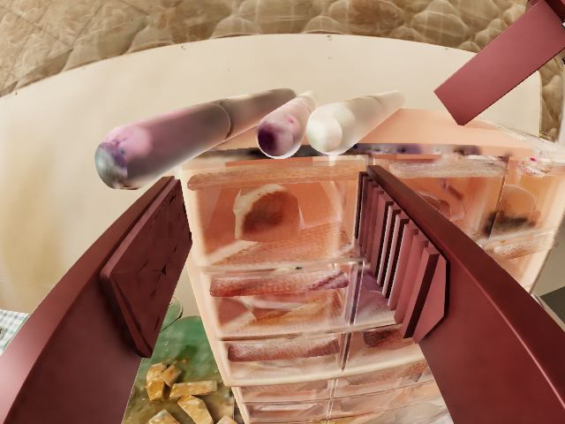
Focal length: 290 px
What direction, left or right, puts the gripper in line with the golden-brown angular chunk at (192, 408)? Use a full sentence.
Relative to the end effector, the golden-brown angular chunk at (192, 408) falls on the left.
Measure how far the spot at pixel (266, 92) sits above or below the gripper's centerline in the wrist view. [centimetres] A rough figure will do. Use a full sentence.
Relative to where the jaws point in the wrist view, the spot at pixel (266, 92) is 3cm up.
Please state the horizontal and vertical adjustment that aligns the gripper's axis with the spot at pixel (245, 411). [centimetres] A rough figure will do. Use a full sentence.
The in-plane displacement from the gripper axis to the spot at pixel (245, 411) amounts to 2cm left and 16cm down.
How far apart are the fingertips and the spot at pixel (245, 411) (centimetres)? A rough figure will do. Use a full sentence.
Right now, the spot at pixel (245, 411) is 16cm from the gripper tips.
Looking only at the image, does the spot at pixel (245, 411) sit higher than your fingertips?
No.
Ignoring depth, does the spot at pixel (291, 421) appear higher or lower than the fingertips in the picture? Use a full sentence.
In the picture, the spot at pixel (291, 421) appears lower than the fingertips.
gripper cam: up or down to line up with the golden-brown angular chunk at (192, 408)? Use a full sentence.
In image space, the end effector points at the golden-brown angular chunk at (192, 408) after moving down.
